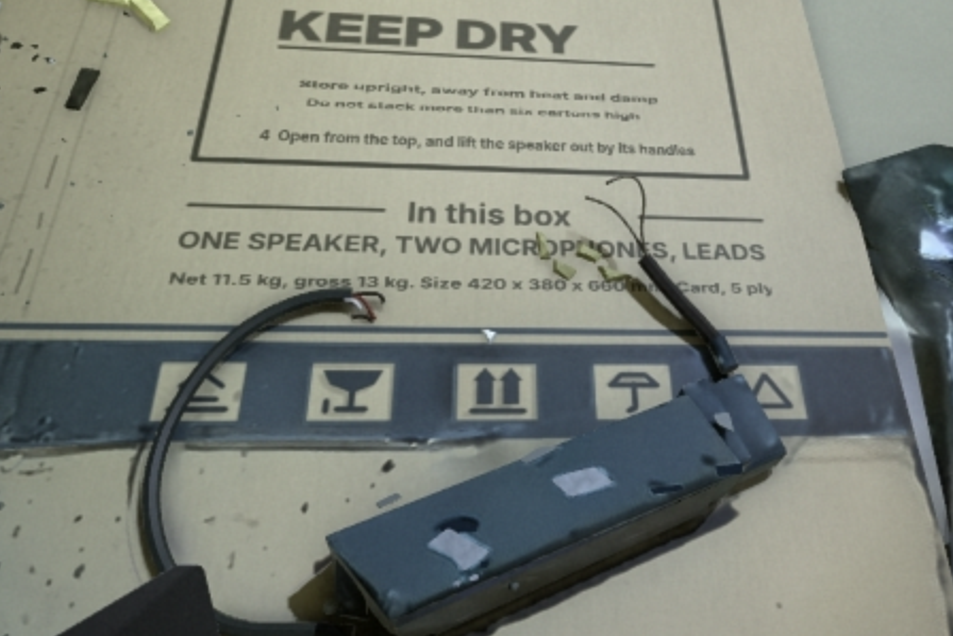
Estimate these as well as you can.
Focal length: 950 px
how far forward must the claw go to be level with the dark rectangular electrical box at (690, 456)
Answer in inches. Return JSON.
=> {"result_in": 13.0}
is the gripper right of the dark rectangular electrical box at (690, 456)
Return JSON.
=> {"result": false}
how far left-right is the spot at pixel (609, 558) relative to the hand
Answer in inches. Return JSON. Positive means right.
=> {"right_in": -0.4}
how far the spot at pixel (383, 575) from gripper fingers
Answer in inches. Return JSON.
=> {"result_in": 14.7}
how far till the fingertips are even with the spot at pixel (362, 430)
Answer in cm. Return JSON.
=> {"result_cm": 35.3}
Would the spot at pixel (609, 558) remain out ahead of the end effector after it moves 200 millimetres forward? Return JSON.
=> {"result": true}
